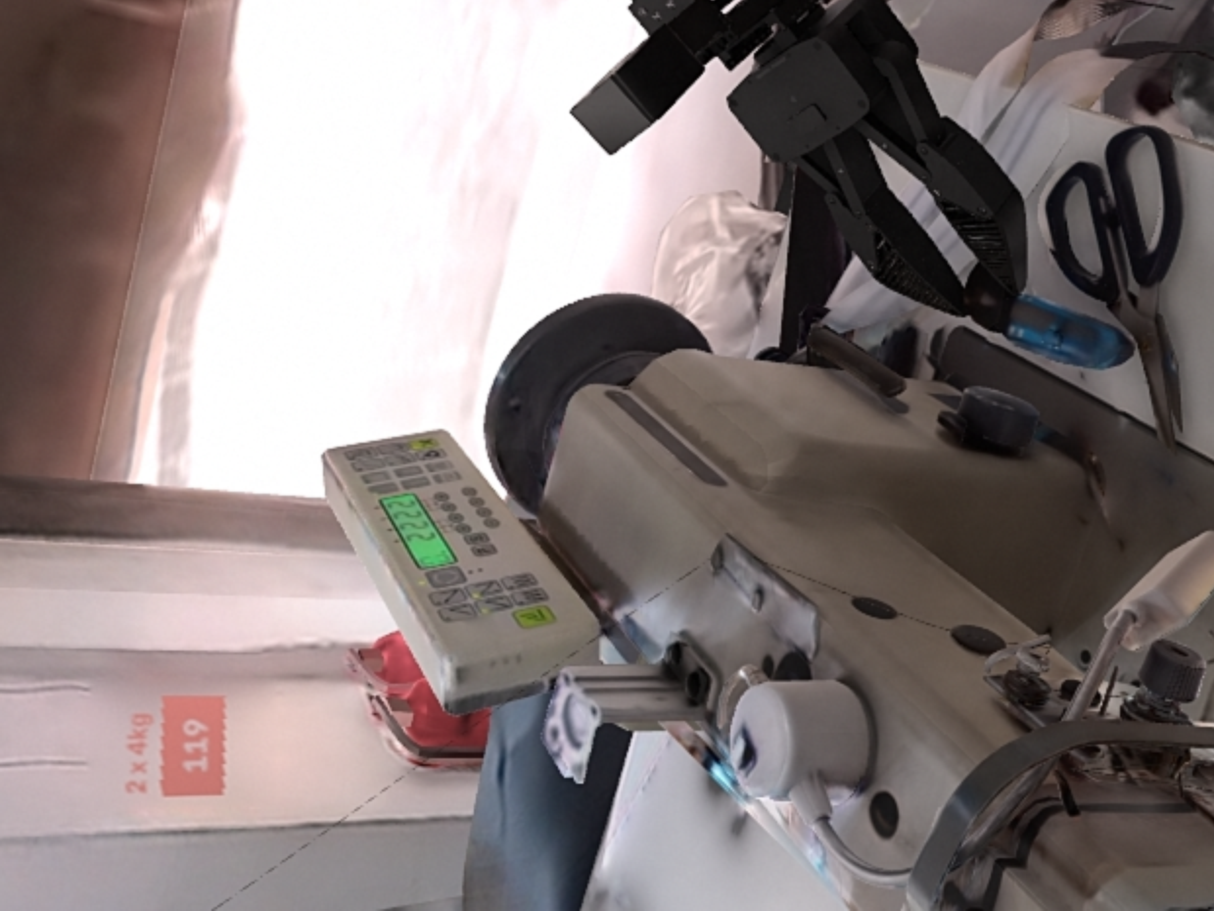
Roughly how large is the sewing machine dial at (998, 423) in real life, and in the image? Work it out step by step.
Physical span ≈ 3.9 cm
Opposite edges: (957, 409), (1033, 435)
Apparent span = √((1033 − 957)² + (435 − 409)²) = 80 px
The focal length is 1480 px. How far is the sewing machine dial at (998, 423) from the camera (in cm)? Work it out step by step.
Depth = focal length × physical span ÷ apparent span = 1480 × 3.9 ÷ 80 = 72.2 cm
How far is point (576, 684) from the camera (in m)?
0.587
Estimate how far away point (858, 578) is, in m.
0.584
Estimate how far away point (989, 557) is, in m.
0.726
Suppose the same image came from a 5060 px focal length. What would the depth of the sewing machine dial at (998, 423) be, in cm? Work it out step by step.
Depth = focal length × physical span ÷ apparent span = 5060 × 3.9 ÷ 80 = 246.7 cm
